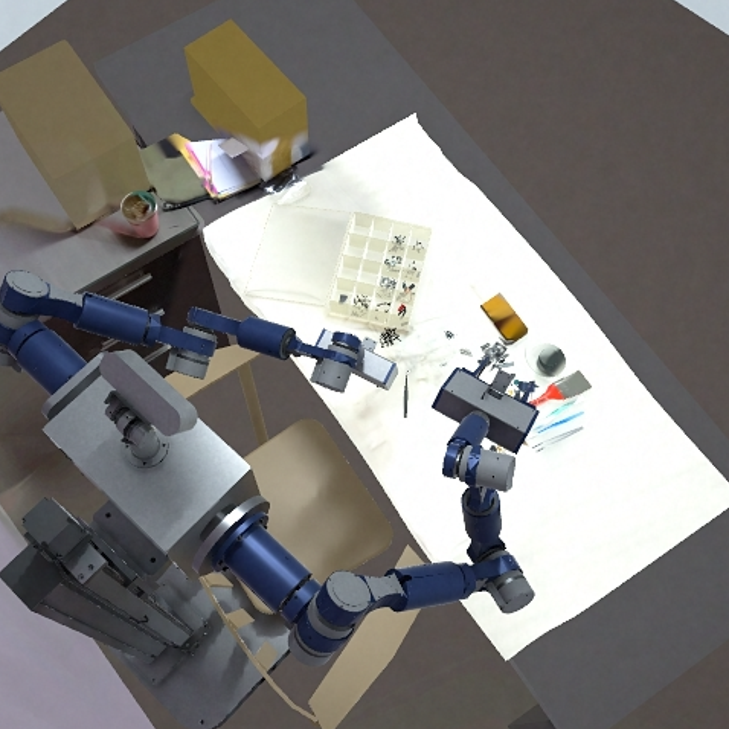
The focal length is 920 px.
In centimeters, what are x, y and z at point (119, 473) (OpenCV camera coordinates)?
(-36.9, 16.4, 136.5)

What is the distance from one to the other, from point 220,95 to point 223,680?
1.37 meters

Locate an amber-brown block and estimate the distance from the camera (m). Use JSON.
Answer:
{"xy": [507, 325], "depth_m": 2.038}

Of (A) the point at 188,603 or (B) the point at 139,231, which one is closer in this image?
(B) the point at 139,231

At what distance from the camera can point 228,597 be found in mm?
2249

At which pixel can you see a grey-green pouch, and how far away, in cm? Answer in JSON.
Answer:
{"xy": [168, 166], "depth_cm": 219.2}

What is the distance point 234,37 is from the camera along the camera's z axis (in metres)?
2.09

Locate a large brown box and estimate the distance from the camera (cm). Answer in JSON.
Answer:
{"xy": [40, 107], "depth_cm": 201.6}

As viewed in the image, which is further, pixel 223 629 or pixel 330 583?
pixel 223 629

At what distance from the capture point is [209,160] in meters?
2.17

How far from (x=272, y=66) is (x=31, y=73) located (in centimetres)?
53.7

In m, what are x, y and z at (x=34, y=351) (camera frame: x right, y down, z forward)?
(-0.543, -0.022, 1.494)

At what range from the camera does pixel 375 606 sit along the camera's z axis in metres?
1.35

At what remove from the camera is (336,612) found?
1.30 m

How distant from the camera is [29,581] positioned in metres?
1.36

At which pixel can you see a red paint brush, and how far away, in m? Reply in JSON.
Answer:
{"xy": [568, 383], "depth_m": 2.002}

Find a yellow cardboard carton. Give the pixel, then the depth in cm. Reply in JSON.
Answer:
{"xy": [244, 107], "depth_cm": 201.9}

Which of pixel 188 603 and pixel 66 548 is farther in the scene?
pixel 188 603

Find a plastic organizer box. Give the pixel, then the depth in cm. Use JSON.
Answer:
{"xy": [354, 252], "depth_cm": 212.9}

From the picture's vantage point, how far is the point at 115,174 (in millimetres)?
2053

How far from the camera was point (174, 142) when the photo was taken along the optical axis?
7.282 feet

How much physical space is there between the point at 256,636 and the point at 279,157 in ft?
3.77

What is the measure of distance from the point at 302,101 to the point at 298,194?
0.22 meters
